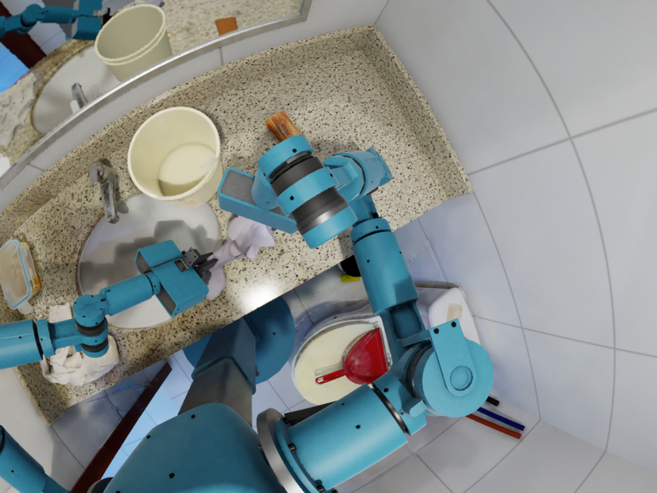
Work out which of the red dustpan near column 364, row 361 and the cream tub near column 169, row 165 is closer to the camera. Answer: cream tub
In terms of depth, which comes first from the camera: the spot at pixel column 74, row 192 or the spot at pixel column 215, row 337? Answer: spot at pixel column 74, row 192
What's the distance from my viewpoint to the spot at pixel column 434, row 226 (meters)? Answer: 1.011
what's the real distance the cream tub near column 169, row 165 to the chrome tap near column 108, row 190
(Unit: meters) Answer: 0.168
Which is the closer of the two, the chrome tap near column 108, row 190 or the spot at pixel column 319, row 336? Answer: chrome tap near column 108, row 190
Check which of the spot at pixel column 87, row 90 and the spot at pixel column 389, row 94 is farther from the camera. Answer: spot at pixel column 389, row 94
